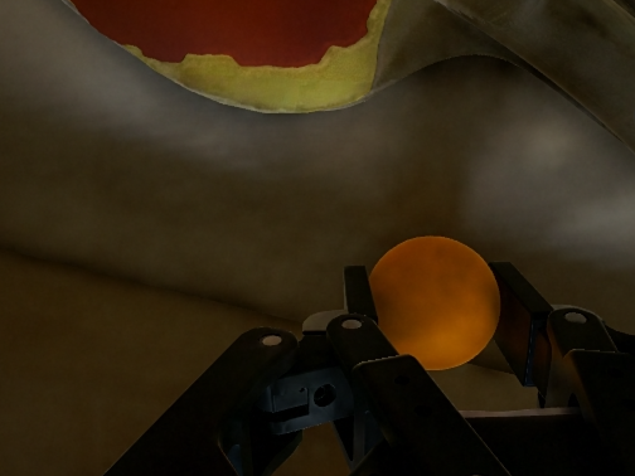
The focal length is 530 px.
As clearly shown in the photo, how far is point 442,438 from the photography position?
0.262 feet

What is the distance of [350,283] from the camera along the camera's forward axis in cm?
15.2

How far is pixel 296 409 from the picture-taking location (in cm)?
12.2

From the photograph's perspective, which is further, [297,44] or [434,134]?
[434,134]

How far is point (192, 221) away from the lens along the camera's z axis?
200 mm

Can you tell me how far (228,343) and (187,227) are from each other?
1.81 inches

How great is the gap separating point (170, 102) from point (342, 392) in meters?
0.11

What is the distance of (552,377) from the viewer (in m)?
0.12

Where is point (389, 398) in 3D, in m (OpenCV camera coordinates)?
(0.012, 0.027, 0.089)

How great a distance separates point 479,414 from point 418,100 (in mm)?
106

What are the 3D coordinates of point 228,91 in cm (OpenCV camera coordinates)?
(-2.7, -4.4, 16.1)

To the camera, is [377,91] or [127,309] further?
[127,309]

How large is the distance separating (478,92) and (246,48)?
72mm

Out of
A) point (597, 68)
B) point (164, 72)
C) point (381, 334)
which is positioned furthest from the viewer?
point (164, 72)

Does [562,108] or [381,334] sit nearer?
[381,334]

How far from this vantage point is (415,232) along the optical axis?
7.62 inches

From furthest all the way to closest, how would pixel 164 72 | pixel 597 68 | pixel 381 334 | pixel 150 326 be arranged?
1. pixel 150 326
2. pixel 164 72
3. pixel 597 68
4. pixel 381 334

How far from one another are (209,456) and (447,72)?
0.429 ft

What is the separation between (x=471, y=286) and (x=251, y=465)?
73 mm

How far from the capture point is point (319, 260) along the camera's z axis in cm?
20.3

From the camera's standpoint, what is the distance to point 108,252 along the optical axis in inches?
8.28

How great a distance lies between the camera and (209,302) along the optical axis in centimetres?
21.6

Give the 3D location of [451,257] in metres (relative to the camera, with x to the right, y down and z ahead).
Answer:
(0.037, 0.005, 0.146)
